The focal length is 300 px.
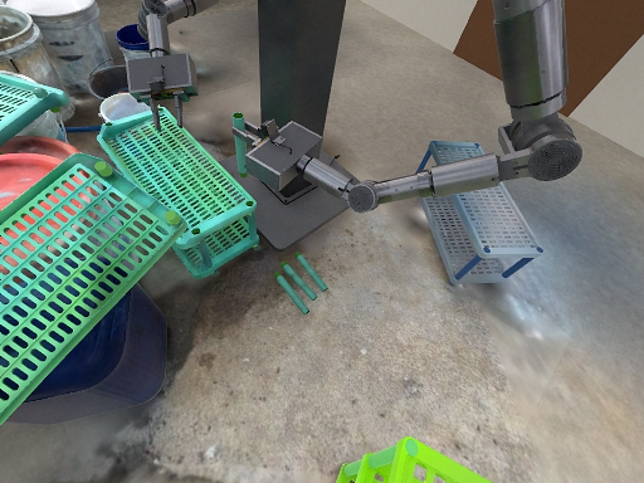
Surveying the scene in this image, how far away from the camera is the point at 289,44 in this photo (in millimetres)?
710

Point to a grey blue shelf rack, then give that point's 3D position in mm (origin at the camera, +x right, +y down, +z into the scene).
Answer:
(481,254), at (476, 40, 896)

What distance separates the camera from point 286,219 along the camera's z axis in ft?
3.603

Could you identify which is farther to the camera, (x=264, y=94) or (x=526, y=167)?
(x=264, y=94)

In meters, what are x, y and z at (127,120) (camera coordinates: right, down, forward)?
(-0.634, -0.396, 0.976)

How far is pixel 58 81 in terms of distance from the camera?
3.925 ft

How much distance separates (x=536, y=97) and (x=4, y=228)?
2.867ft

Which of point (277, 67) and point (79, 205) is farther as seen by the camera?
point (277, 67)

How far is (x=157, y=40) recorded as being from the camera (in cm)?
72.6

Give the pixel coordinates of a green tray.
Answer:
[101, 169]

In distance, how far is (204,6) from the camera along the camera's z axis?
0.872 metres

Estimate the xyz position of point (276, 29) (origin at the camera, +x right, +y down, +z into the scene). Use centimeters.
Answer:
(-11.0, -50.8, 71.7)

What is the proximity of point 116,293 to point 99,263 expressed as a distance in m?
0.068

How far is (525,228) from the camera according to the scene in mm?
979

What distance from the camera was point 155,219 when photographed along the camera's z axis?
0.558 metres

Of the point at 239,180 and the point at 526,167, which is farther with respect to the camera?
the point at 239,180

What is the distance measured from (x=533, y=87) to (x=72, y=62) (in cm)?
168.7

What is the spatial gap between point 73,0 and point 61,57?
23.8 cm

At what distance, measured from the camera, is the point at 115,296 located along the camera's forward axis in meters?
0.496
